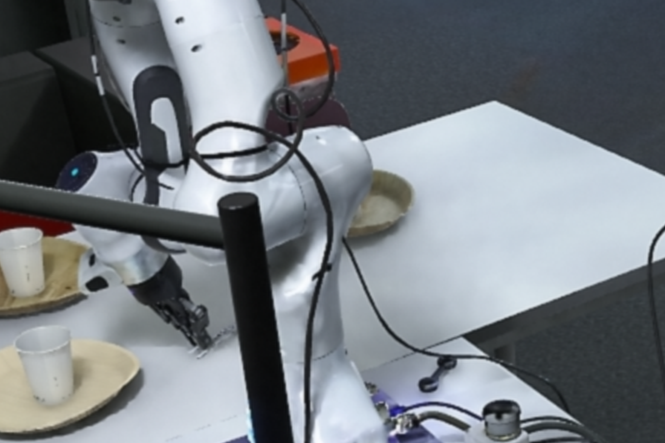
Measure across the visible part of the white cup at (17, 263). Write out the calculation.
Actual span ≈ 10.9 cm
Endpoints: (16, 229), (18, 297)
Apparent span = √((18 − 16)² + (297 − 229)²) = 68 px
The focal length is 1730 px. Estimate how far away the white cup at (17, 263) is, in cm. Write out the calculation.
Depth = focal length × actual span / apparent span = 1730 × 10.9 / 68 = 277.3 cm
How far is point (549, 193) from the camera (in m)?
2.851
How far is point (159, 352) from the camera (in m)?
2.473
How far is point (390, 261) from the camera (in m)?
2.671
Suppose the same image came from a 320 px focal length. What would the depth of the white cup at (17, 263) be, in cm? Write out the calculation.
Depth = focal length × actual span / apparent span = 320 × 10.9 / 68 = 51.3 cm
